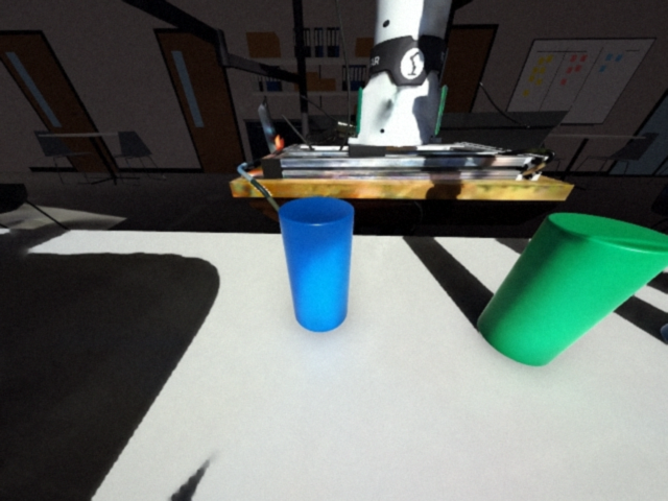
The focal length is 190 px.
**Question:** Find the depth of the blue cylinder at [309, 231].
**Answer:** 0.066 meters or so.

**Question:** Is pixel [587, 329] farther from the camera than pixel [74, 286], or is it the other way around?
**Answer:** Pixel [74, 286] is the more distant one.

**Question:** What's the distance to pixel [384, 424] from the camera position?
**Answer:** Approximately 0.069 meters.

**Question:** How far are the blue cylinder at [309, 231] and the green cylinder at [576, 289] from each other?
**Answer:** Just about 0.090 meters.

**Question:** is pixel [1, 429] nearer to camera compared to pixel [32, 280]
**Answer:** yep

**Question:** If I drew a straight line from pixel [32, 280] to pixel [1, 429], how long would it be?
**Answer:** 0.118 meters or so.

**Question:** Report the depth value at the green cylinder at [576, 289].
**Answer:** 0.064 meters, roughly.

